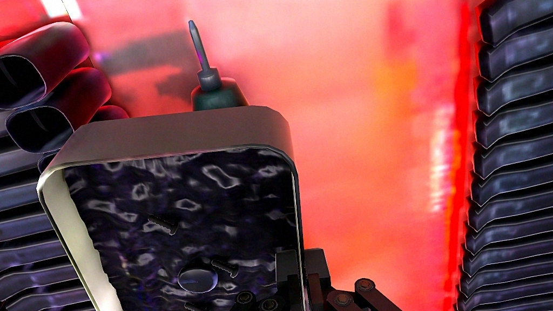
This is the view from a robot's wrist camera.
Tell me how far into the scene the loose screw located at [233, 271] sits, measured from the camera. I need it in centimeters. Maybe 17.8 centimeters.
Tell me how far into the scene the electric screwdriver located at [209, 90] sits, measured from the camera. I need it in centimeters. Maybe 21.8 centimeters.
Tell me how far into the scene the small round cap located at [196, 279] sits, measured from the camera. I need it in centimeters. Maybe 18.0 centimeters.
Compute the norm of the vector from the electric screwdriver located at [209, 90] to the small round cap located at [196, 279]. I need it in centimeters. Looks like 9.6 centimeters.
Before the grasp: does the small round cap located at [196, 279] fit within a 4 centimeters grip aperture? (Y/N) Y
